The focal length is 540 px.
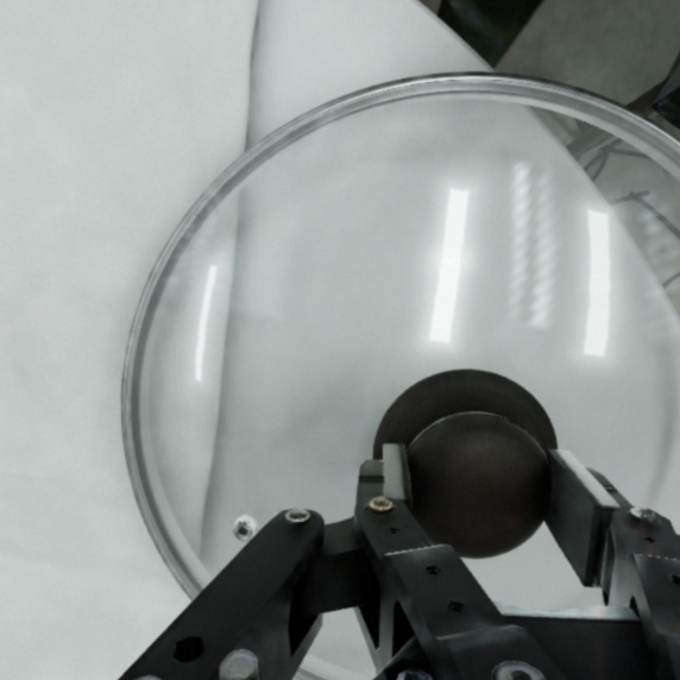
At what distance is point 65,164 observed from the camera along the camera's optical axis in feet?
0.710

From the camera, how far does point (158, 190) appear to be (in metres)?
0.217

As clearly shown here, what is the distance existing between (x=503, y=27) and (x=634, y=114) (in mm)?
355

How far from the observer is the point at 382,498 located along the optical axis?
0.120 metres

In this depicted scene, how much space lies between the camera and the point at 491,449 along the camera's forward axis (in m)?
0.147

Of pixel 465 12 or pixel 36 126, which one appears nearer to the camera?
pixel 36 126

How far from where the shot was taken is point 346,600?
0.379 ft

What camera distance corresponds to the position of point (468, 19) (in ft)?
1.608

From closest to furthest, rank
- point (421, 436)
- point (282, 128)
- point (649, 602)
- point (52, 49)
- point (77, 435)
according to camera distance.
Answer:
point (649, 602)
point (421, 436)
point (282, 128)
point (52, 49)
point (77, 435)

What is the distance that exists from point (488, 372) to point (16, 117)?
20.2cm

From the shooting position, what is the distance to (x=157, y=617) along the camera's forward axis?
25.1 centimetres

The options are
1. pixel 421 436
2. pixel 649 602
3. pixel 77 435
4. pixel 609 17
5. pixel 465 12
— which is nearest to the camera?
pixel 649 602

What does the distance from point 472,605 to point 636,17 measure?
107.3cm

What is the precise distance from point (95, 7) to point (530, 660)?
24.3 centimetres

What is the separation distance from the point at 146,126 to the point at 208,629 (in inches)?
7.40

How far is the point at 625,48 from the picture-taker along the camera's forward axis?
87.5 centimetres

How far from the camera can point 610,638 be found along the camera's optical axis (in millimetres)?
85

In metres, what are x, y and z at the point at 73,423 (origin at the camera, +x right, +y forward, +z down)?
(-0.114, 0.237, 0.036)

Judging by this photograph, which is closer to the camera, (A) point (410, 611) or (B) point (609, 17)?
(A) point (410, 611)

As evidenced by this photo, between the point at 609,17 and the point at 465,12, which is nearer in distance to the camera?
the point at 465,12

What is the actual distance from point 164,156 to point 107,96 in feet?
0.098

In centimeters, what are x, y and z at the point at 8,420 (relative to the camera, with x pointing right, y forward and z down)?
(-14.2, 23.9, 3.5)

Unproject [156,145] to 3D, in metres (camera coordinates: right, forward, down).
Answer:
(-0.071, 0.213, -0.075)
